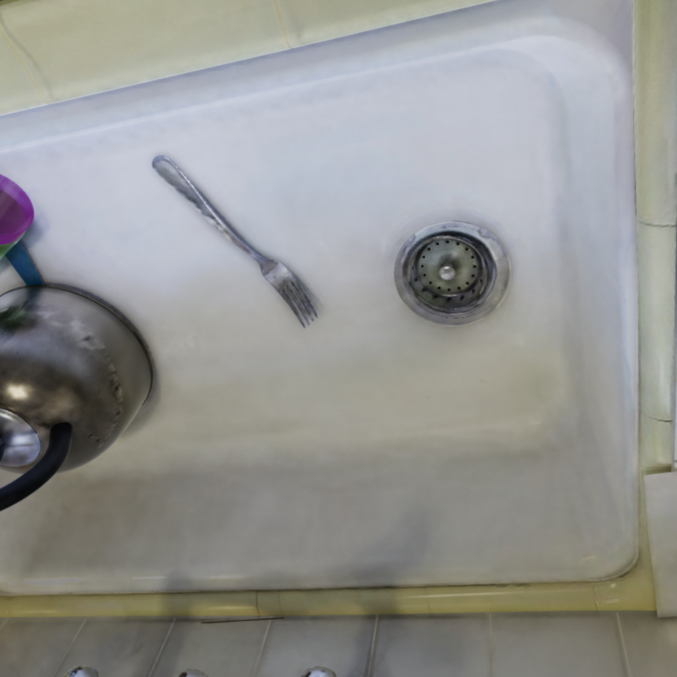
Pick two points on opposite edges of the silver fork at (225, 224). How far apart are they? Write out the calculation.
Actual size ~ 20.5 cm
Endpoints: (159, 155), (311, 313)
Apparent size = sqrt((311 - 159)**2 + (313 - 155)**2) = 219 px
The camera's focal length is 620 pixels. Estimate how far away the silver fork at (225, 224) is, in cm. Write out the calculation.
Depth = focal length * actual size / apparent size = 620 * 20.5 / 219 = 58.0 cm
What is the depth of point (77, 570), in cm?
69.9
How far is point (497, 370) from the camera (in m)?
0.65
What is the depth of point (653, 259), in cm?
38.4
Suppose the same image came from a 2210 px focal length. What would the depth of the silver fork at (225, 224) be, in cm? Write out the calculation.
Depth = focal length * actual size / apparent size = 2210 * 20.5 / 219 = 206.9 cm
